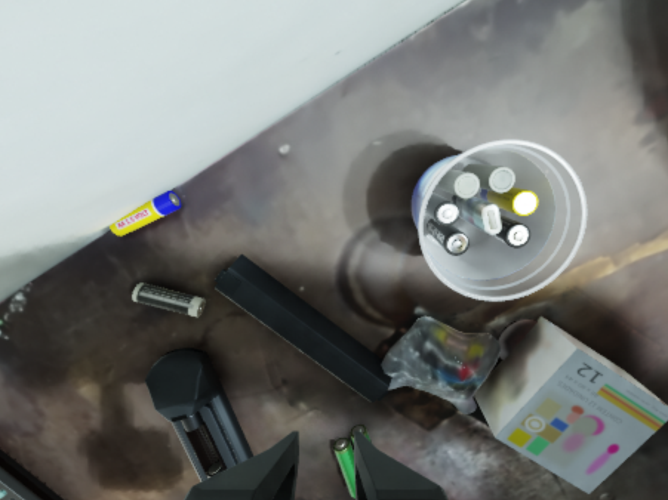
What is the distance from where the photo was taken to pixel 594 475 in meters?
0.241

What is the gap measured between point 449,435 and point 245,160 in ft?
0.892

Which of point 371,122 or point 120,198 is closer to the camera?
point 120,198

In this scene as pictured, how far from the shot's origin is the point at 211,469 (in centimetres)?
28.9

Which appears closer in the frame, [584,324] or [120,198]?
[120,198]

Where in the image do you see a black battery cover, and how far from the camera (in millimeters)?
(305, 321), 257 millimeters

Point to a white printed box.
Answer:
[529,386]

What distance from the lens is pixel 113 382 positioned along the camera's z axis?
29.4 centimetres

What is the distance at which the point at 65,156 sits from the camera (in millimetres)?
106

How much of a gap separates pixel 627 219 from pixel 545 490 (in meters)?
0.236

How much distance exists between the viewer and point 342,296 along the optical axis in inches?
10.31

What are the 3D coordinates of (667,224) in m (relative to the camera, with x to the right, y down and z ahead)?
(0.231, -0.019, 0.233)

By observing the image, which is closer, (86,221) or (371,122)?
(86,221)

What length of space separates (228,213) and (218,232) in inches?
0.66

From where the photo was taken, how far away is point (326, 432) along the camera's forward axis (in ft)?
0.975

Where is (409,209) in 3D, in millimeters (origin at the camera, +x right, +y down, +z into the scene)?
(53, -30, 240)

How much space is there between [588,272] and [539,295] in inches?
1.45

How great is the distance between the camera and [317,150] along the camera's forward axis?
0.232 meters

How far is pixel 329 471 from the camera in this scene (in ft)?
1.011
